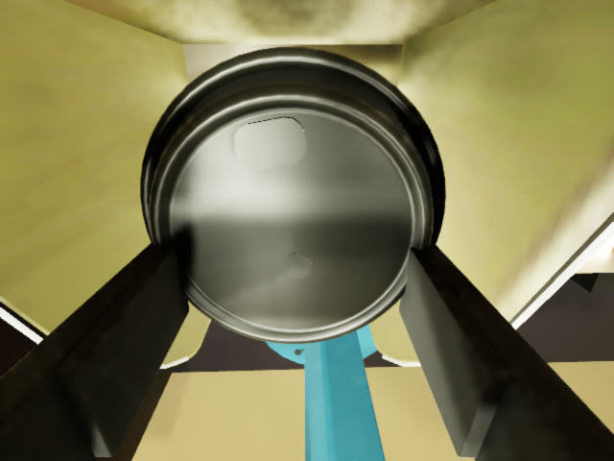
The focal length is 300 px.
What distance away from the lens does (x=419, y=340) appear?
0.075 meters

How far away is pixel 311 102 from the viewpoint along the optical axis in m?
0.065

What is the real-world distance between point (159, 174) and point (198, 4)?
0.139 feet

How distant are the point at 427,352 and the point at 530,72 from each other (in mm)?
62

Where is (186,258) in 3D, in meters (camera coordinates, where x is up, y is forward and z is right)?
(-0.008, 0.083, -0.033)

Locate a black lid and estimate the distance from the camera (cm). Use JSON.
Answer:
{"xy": [263, 166], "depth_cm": 7.0}

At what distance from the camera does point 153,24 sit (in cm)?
9.6

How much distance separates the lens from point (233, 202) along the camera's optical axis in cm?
7.6

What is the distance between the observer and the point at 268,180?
0.073 m

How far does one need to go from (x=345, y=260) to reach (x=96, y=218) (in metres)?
0.068

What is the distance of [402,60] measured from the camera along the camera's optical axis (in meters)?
0.137

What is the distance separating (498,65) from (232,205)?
0.231ft

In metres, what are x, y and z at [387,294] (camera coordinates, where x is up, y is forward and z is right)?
(-0.018, 0.088, 0.023)

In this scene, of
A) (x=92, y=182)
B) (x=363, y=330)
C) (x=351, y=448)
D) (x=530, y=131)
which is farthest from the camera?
(x=363, y=330)

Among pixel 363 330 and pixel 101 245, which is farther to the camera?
pixel 363 330

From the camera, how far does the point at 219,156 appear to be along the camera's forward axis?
71 mm

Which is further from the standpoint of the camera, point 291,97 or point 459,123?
point 459,123

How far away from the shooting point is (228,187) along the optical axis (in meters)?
0.074
